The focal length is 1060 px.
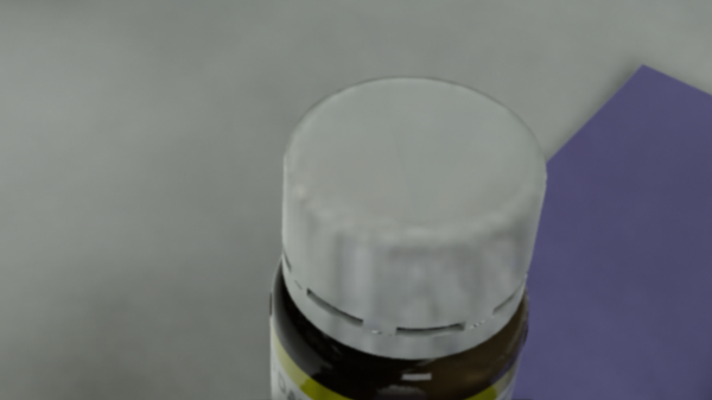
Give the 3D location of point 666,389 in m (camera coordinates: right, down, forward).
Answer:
(0.062, 0.038, 0.220)

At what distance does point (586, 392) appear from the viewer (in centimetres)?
21.5

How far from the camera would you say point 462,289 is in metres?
0.08

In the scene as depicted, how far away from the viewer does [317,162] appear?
0.08m

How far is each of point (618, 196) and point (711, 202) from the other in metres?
0.02

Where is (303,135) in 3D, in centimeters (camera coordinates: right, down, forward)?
(-0.4, -0.5, 8.6)

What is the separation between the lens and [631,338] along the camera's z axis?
0.23m

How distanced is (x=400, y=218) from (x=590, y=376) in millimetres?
150

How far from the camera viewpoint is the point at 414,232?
3.10 inches

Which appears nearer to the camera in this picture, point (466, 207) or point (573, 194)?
point (466, 207)

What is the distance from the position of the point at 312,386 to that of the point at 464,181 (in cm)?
2.3

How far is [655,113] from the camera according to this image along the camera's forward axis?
0.30 meters

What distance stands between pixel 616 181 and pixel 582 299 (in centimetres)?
4.6

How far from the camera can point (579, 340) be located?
22.6 centimetres

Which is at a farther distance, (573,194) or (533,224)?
(573,194)

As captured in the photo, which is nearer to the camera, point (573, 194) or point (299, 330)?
point (299, 330)

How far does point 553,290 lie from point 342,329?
156 millimetres

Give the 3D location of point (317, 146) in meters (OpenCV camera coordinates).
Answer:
(-0.003, -0.004, 0.085)

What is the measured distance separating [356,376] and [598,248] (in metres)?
0.17

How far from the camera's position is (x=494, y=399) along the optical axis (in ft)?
0.31

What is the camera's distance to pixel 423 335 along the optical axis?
0.09 m
